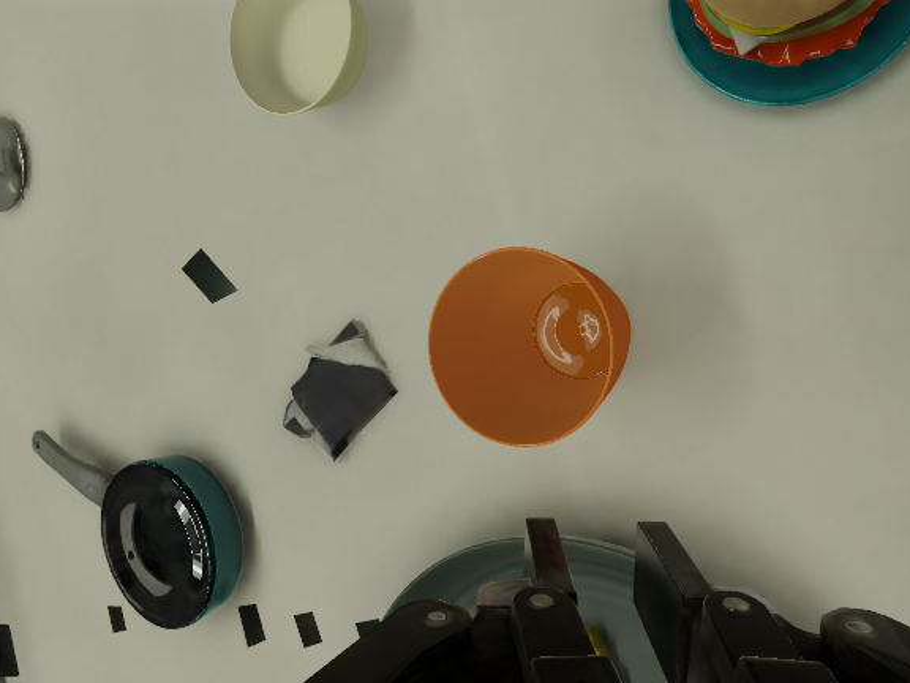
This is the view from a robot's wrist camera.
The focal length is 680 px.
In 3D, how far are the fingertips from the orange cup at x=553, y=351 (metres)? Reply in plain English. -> Roughly 0.180 m.
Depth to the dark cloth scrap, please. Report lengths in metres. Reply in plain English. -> 0.406 m from the camera.
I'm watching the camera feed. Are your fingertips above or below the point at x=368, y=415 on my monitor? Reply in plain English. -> The fingertips appear below the point at x=368, y=415 in the image.
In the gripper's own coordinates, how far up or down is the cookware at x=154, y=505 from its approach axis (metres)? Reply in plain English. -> It's 0.092 m down in the gripper's frame.
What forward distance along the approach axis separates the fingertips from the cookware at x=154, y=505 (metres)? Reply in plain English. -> 0.265 m more.
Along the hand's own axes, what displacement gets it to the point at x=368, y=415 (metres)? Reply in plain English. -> Move the gripper 0.090 m left, 0.023 m down and 0.229 m forward.
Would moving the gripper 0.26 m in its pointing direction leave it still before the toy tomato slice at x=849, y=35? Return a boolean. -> False
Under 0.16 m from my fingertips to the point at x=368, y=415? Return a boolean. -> False
